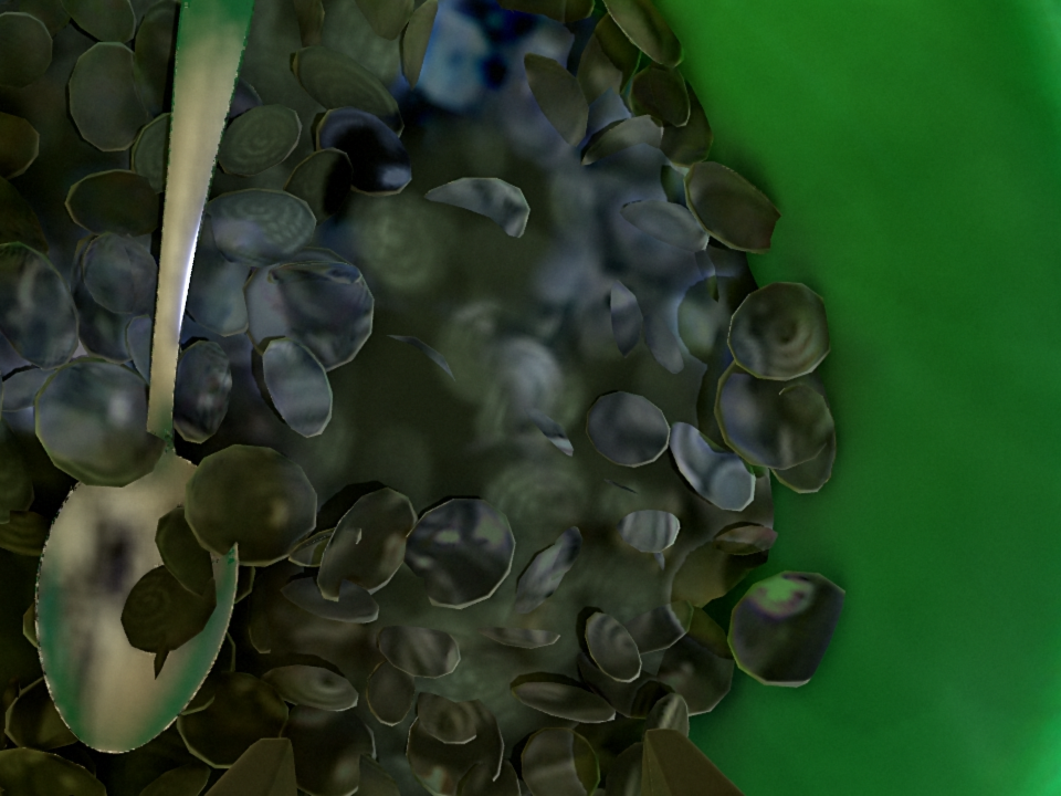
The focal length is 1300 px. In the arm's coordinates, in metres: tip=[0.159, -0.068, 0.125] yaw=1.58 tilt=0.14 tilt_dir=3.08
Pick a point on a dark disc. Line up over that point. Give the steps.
Dark disc: pixel (462, 532)
Spot straight below the gripper: (454, 325)
Offset right in the picture ≈ 0.002 m
Offset up in the picture ≈ -0.042 m
Picture right, in the arm's axes = (cos(yaw), sin(yaw)) = (cos(1.58), sin(1.58)) = (-0.009, 1.000)
Picture up, in the arm's axes = (-sin(yaw), cos(yaw)) = (-1.000, -0.009)
Move = offset right × picture right + offset up × picture up = 0.002 × (-0.009, 1.000) + (-0.042) × (-1.000, -0.009) = (0.042, 0.002) m
Goal = tip + move = (0.159, -0.068) + (0.042, 0.002) = (0.201, -0.066) m
Distance to move = √(0.042² + 0.002²) = 0.042 m
Lined up to begin with (within 0.02 m)? 0.042 ≥ 0.02, so no
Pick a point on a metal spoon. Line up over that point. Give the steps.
Metal spoon: pixel (90, 572)
Spot straight below the gripper: (454, 325)
Offset right in the picture ≈ -0.074 m
Offset up in the picture ≈ -0.044 m
Picture right, in the arm's axes = (cos(yaw), sin(yaw)) = (cos(1.58), sin(1.58)) = (-0.009, 1.000)
Picture up, in the arm's axes = (-sin(yaw), cos(yaw)) = (-1.000, -0.009)
Move = offset right × picture right + offset up × picture up = -0.074 × (-0.009, 1.000) + (-0.044) × (-1.000, -0.009) = (0.045, -0.074) m
Goal = tip + move = (0.159, -0.068) + (0.045, -0.074) = (0.204, -0.142) m
Distance to move = √(0.045² + (-0.074)²) = 0.087 m
Lined up to begin with (within 0.02 m)? 0.087 ≥ 0.02, so no
